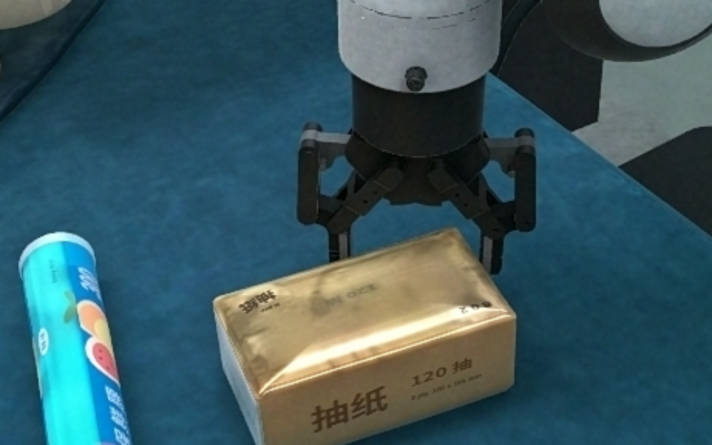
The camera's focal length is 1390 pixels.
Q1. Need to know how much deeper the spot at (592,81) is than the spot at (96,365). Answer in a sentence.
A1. The depth offset of the spot at (592,81) relative to the spot at (96,365) is 24.1 inches.

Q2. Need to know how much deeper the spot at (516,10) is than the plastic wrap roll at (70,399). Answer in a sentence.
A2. The depth offset of the spot at (516,10) relative to the plastic wrap roll at (70,399) is 16.7 inches.

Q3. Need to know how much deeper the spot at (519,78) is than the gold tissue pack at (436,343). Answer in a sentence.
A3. The depth offset of the spot at (519,78) relative to the gold tissue pack at (436,343) is 22.8 inches.

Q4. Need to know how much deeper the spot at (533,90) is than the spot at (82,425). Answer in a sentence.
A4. The depth offset of the spot at (533,90) relative to the spot at (82,425) is 24.3 inches.

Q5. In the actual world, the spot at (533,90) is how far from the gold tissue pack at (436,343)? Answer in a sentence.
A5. The Euclidean distance from the spot at (533,90) to the gold tissue pack at (436,343) measures 25.4 inches.

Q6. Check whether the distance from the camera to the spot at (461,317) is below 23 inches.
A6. No

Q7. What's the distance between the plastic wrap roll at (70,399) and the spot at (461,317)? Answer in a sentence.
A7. The segment joining the plastic wrap roll at (70,399) and the spot at (461,317) has a length of 9.1 inches.

